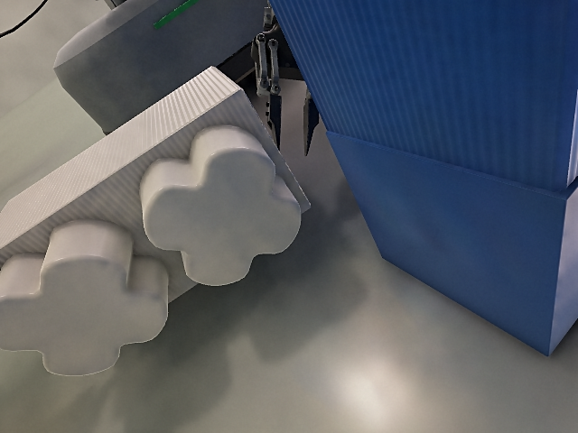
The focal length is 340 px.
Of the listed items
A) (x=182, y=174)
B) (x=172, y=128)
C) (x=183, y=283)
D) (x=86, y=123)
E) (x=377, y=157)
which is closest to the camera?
(x=377, y=157)

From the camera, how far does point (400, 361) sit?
27.0cm

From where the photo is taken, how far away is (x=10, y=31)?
1.756 feet

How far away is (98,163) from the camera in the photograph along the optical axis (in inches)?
13.19

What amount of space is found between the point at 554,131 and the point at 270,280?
311 millimetres

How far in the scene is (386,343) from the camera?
284 mm

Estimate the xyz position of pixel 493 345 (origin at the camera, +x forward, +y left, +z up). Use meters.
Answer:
(0.249, -0.150, -0.095)

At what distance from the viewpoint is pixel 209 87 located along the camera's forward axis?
34.6cm

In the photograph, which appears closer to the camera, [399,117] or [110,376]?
[399,117]

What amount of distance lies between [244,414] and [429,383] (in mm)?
158

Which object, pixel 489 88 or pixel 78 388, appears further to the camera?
pixel 78 388

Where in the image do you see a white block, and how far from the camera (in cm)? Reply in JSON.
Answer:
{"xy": [63, 289], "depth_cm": 26.6}

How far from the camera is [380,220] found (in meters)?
0.28

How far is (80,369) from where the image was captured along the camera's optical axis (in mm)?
310

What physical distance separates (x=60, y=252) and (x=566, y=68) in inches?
12.38

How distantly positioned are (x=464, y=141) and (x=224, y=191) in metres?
0.18

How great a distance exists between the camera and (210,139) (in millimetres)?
277

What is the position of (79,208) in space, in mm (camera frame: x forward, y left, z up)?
(294, 180, 7)
